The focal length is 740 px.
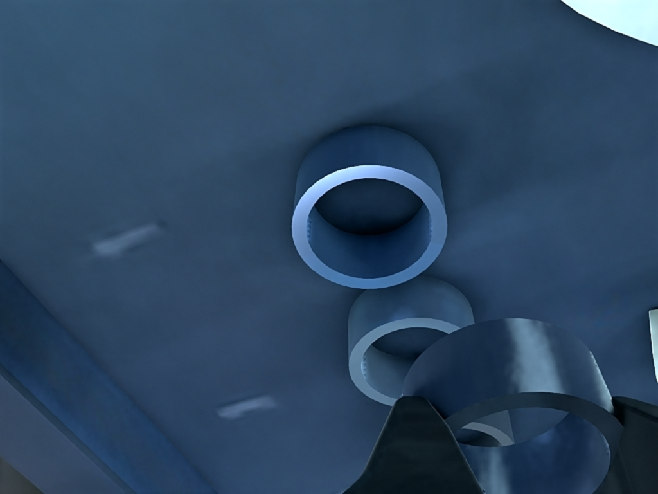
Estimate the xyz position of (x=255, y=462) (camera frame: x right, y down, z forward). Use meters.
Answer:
(-0.017, 0.049, 0.170)

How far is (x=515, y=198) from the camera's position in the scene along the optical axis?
122 mm

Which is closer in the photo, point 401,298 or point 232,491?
point 401,298

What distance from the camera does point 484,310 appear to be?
0.453 feet

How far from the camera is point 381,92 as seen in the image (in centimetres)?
11.1

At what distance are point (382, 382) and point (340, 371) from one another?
0.042ft

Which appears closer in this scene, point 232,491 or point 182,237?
point 182,237

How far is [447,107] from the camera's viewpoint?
112 millimetres

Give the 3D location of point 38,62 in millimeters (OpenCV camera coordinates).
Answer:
(-43, -27, 109)

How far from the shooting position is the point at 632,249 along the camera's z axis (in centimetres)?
12.8

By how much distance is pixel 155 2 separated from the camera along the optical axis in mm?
103

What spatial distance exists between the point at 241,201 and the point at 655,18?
6.7 centimetres

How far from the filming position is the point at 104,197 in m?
0.124

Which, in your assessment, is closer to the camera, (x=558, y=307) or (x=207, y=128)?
(x=207, y=128)

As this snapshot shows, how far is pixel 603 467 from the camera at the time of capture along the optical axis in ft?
0.266

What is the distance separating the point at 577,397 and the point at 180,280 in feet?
0.267
